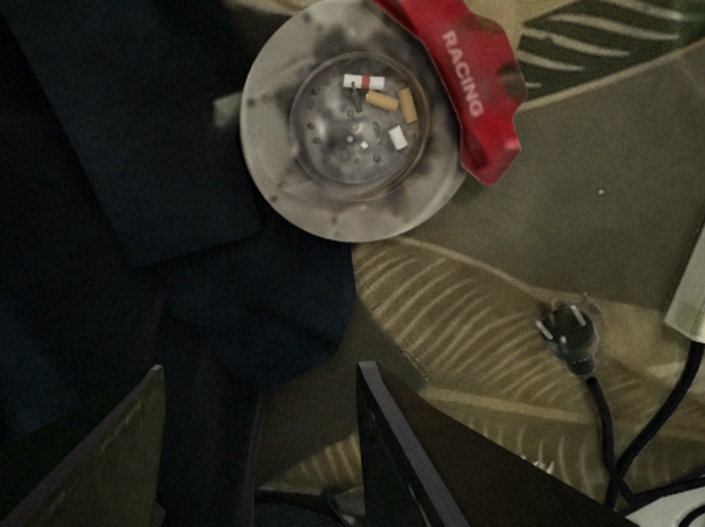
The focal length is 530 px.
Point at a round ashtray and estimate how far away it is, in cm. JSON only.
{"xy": [475, 94], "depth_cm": 28.7}
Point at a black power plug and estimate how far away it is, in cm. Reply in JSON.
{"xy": [566, 332], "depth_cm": 36.4}
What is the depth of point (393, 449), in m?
0.082
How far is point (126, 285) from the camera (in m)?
0.297
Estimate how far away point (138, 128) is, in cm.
30.7
